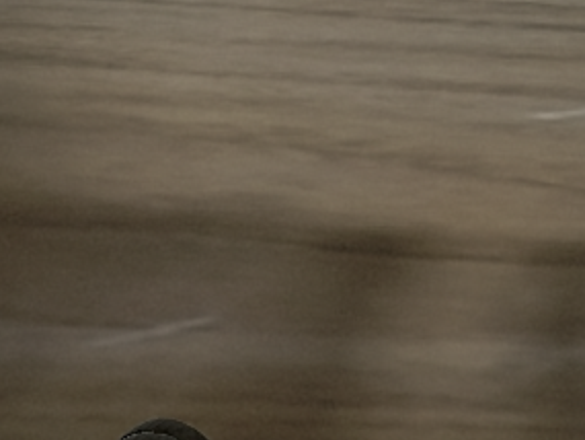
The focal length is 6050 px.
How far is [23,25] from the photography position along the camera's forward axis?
0.663 m

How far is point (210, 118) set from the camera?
2.123 feet

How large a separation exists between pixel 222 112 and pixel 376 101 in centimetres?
1.7

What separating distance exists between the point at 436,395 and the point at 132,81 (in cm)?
6.7

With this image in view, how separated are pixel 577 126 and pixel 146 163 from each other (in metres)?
0.046

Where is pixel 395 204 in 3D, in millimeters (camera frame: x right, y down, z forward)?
(11, -2, 633)

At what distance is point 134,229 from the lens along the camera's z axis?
2.066ft

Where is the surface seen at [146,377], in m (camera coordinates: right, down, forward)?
(-0.015, 0.016, 0.607)

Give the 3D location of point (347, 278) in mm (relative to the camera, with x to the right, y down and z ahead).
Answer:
(6, 6, 622)

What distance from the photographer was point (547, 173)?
638 mm

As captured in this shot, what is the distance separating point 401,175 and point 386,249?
1.4 cm

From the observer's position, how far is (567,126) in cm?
64.6

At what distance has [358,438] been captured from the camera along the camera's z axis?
599 millimetres

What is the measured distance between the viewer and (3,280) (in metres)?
0.622

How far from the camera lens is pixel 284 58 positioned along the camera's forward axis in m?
0.657

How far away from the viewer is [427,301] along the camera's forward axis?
61.8 centimetres
